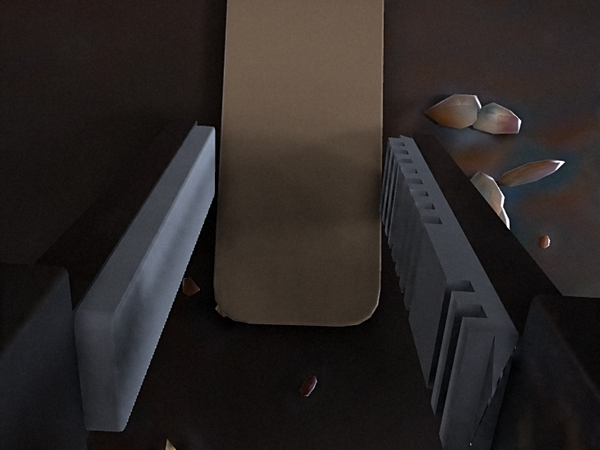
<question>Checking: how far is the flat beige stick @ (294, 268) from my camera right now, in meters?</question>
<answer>~0.096 m</answer>
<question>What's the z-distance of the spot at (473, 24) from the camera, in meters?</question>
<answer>~0.118 m</answer>
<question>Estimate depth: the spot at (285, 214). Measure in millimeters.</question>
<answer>~99 mm</answer>
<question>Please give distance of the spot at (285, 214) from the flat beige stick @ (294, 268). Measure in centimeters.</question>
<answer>~0.9 cm</answer>
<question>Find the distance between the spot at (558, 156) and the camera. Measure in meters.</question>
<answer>~0.112 m</answer>
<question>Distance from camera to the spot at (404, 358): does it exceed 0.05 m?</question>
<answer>Yes</answer>
